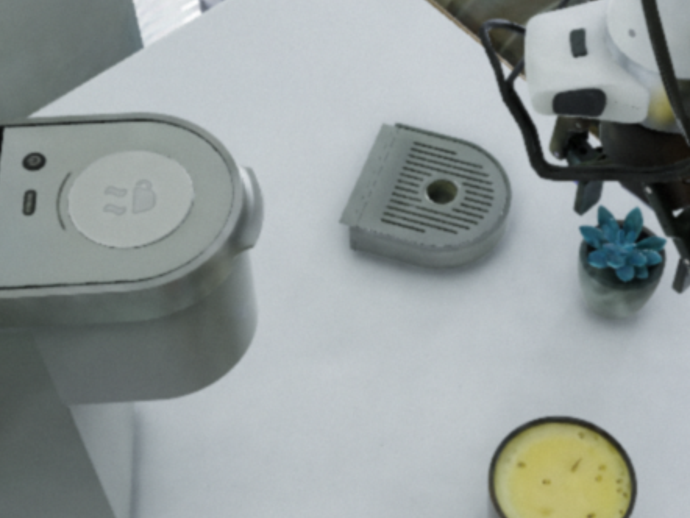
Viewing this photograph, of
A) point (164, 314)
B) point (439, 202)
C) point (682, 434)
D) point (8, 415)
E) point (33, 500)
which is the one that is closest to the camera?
point (164, 314)

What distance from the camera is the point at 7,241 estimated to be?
692 millimetres

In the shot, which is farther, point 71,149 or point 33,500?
point 33,500

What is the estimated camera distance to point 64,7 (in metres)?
1.65

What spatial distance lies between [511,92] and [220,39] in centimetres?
41.3

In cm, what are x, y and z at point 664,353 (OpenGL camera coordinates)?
(22.9, -6.8, -99.1)

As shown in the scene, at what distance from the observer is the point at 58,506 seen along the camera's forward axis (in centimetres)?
86.3

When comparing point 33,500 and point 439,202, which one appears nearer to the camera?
point 33,500

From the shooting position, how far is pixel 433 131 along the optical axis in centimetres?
107.9

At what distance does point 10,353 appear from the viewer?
0.72 m

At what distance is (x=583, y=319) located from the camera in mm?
1011

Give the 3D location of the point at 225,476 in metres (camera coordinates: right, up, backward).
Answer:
(-0.081, -0.147, -0.951)

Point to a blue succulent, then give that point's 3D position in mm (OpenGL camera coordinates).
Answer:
(606, 264), at (181, -4, -960)

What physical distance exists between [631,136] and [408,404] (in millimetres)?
263

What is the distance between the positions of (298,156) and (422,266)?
14.6cm

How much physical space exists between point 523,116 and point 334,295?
0.25 m

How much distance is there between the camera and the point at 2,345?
711mm

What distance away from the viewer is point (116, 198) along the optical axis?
704mm
